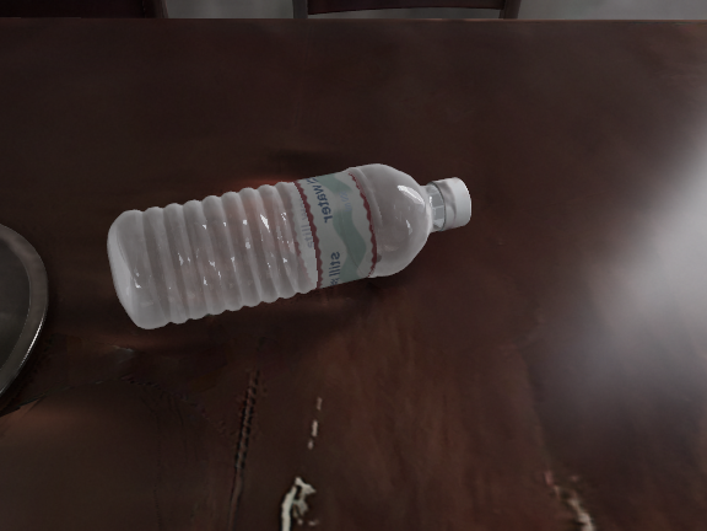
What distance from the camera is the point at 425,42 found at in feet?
1.747

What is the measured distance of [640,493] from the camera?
0.243m

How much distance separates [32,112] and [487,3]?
83.8 cm

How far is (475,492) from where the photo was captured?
24.0 cm

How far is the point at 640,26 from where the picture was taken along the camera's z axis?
56.3 cm

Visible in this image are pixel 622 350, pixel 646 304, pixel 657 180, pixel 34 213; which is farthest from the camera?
pixel 657 180

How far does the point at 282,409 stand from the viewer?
262 mm

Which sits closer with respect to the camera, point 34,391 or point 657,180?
point 34,391

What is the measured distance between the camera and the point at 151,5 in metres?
0.724

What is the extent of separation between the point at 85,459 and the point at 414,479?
5.94 inches

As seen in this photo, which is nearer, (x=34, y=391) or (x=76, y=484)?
(x=76, y=484)

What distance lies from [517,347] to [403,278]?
74 mm

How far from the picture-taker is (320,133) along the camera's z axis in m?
0.423

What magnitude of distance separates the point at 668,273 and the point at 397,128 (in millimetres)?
214

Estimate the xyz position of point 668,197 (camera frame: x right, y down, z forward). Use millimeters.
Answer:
(214, -47, 380)

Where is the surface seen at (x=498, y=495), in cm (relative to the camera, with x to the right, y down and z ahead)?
(6.3, 10.1, 23.9)

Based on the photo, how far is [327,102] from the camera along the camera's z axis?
454 mm
